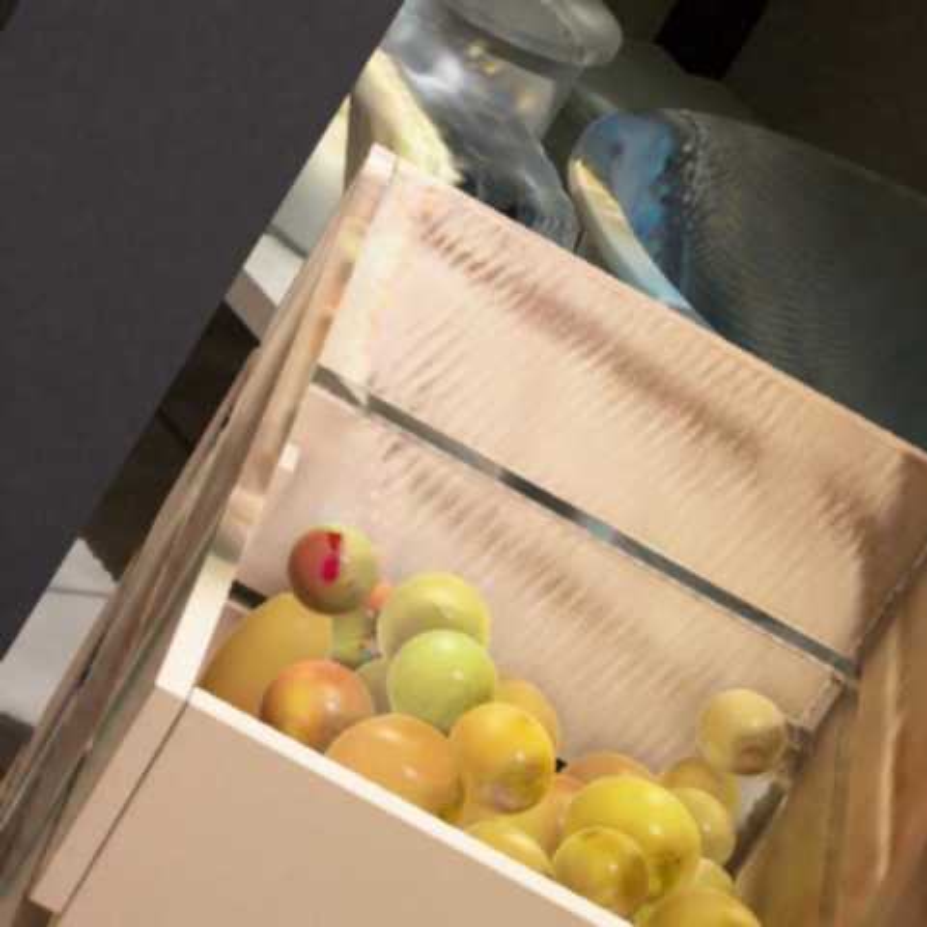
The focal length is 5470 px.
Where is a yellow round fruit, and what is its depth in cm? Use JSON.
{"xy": [756, 738], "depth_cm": 209.5}
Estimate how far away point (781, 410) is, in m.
2.097
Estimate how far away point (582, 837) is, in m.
1.974
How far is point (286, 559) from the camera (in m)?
2.131
